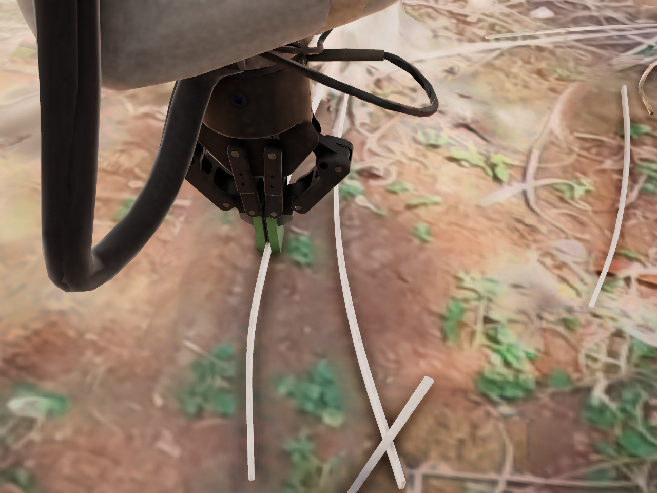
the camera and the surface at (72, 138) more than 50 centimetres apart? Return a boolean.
false
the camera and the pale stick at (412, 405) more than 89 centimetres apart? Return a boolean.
false
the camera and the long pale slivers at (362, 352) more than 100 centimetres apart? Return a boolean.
false
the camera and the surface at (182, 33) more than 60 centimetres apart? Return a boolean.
false
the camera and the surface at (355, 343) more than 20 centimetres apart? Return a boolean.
true
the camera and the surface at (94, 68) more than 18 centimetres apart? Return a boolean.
true
